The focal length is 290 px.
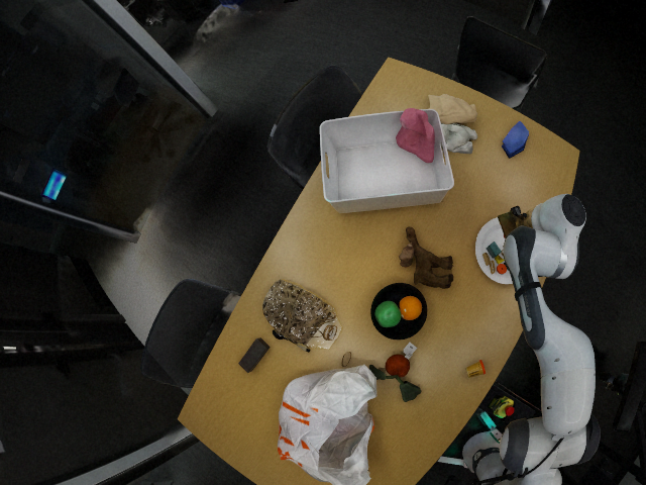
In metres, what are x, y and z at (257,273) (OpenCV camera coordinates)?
(-0.231, 0.109, 0.994)

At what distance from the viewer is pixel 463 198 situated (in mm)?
882

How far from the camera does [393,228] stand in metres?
0.918

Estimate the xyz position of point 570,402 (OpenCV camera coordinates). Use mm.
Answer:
(394, 254, 282)

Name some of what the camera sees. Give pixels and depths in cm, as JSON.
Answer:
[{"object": "brown toy moose", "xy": [422, 266], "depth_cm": 82.5}, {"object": "white plastic bin", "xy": [389, 167], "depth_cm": 95.7}, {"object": "white plastic bag", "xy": [325, 410], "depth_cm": 72.9}, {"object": "beige cloth", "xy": [444, 107], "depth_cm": 86.8}]

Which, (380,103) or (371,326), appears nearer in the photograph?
(371,326)

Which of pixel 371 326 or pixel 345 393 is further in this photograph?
pixel 371 326

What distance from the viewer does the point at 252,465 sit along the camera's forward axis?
2.825 ft

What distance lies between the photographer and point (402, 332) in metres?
0.834

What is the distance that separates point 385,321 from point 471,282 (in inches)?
12.46

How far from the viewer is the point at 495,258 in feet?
2.671

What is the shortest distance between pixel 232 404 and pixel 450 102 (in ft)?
4.457

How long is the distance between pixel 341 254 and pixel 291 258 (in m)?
0.175

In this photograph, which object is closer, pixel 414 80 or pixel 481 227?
pixel 481 227

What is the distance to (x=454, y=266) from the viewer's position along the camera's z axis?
0.852 meters

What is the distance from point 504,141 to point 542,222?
20.55 inches

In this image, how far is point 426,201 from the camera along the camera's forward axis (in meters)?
0.865

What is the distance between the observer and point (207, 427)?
927mm
